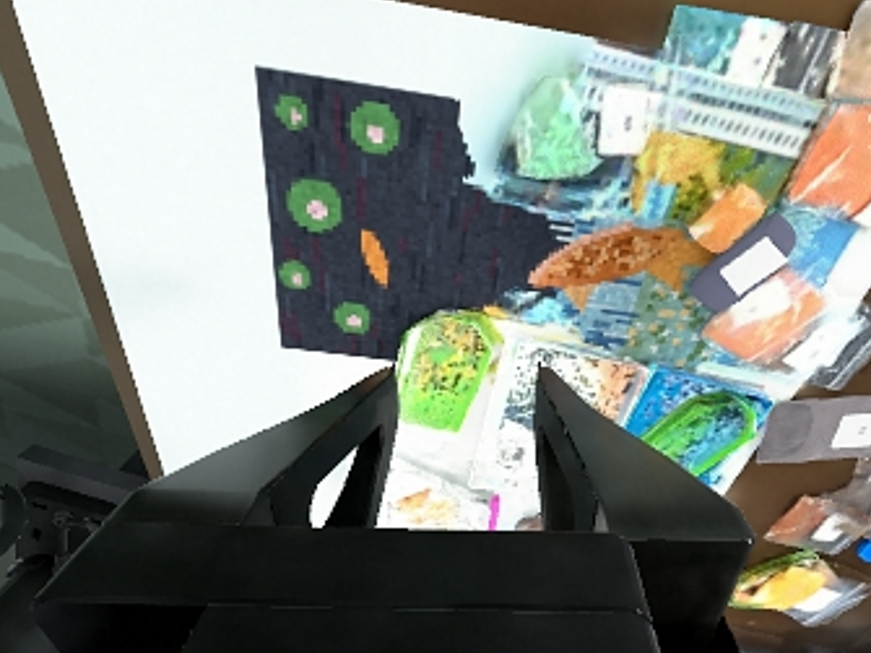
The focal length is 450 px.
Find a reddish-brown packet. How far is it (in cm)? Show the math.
Location: (828, 532)
Opposite edges: (782, 516), (860, 534)
Apparent span = √((860 − 782)² + (534 − 516)²) = 80 px
True span ≈ 5.8 cm
Distance from the camera = focal length × true span / apparent span = 450 × 5.8 / 80 = 32.6 cm
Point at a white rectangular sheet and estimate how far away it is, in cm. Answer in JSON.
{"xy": [209, 133], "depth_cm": 20.6}
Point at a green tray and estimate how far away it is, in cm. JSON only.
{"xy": [425, 388], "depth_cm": 27.3}
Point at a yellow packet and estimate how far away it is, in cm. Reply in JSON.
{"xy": [815, 602], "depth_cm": 36.5}
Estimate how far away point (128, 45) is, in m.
0.190
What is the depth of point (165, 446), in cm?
30.1
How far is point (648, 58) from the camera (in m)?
0.191
